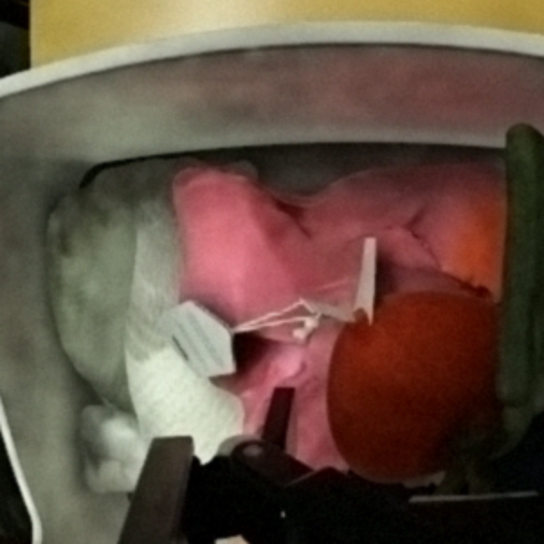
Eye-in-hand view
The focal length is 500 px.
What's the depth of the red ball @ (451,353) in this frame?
0.136 m.
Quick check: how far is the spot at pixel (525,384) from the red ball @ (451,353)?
0.028 m.
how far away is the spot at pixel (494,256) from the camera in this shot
0.160 m.
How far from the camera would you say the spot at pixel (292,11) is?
0.245 m.
